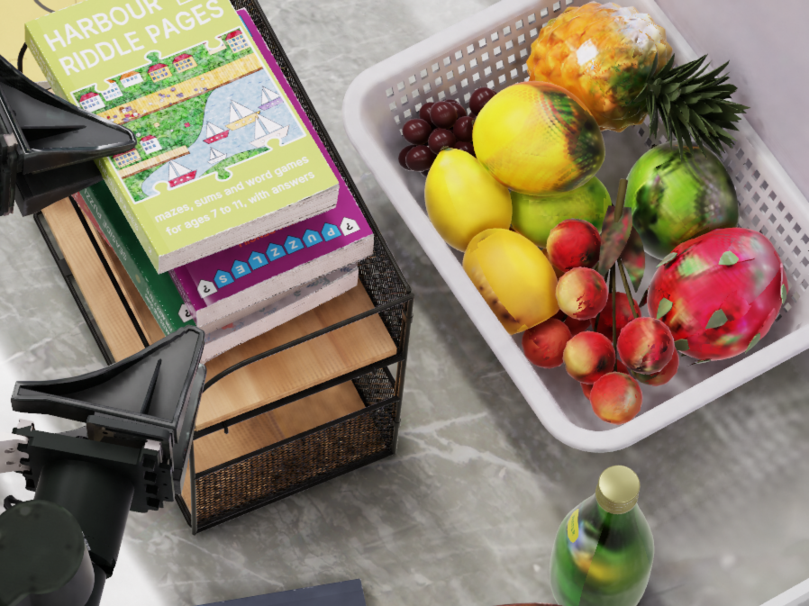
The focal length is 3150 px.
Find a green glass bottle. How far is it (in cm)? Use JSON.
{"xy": [587, 564], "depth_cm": 214.8}
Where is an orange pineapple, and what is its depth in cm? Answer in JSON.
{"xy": [577, 54], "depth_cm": 230.3}
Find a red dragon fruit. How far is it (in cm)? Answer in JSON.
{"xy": [728, 272], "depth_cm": 226.5}
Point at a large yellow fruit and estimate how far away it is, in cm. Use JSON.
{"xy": [540, 141], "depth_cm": 225.9}
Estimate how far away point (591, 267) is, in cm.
228.8
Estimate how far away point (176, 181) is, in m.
2.018
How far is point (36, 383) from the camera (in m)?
1.867
